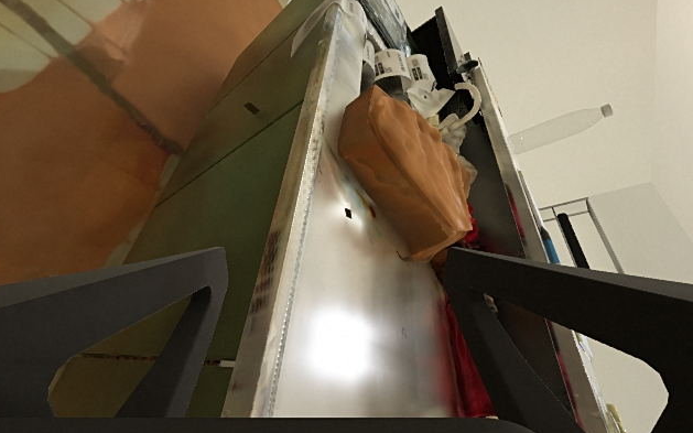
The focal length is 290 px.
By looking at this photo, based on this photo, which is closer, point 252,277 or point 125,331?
point 252,277

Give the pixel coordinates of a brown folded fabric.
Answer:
(393, 114)

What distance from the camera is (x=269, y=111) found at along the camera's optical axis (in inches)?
26.97

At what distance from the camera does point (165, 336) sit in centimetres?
44.7

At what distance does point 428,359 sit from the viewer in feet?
1.915

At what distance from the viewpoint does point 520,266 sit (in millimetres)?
66

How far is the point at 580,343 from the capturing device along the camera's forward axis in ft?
1.889

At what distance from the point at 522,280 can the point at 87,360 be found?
911mm

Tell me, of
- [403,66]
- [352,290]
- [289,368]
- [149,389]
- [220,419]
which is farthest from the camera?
[403,66]

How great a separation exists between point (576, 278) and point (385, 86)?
113.2 cm

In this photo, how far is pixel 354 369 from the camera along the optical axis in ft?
1.304

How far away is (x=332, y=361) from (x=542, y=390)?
1.095 feet

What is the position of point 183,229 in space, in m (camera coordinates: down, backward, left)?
(0.030, -0.655, 0.396)

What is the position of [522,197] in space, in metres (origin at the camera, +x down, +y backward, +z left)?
(-0.046, -0.685, -0.393)

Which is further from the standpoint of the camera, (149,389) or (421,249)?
(421,249)

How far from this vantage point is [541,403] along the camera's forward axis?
0.070m

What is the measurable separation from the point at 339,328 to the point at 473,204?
84.9cm

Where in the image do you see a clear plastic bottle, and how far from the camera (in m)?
[547, 132], 0.794 m

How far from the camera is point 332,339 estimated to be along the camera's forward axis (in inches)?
14.88
